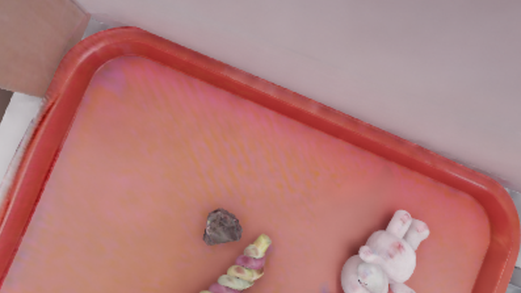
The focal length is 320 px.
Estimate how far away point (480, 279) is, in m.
0.281
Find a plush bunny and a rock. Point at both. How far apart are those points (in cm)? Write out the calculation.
Plush bunny: pixel (360, 275), depth ≈ 24.0 cm
Rock: pixel (222, 225), depth ≈ 23.6 cm
Gap in the image plane ≈ 11.1 cm
Depth gap = 24.0 − 23.6 = 0.4 cm
Total distance = √(gap in the image plane² + depth gap²) = √(11.1² + 0.4²) = 11.1 cm
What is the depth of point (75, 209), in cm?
25.5
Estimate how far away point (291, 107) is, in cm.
25.8
